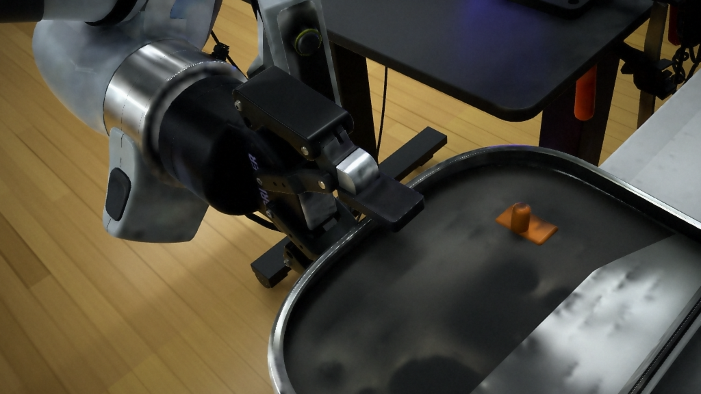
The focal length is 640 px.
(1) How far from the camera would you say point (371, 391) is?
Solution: 25.9 centimeters
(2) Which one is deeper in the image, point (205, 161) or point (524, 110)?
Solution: Point (524, 110)
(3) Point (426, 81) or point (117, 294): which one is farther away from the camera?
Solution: Point (117, 294)
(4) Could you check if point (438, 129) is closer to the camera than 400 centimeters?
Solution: Yes
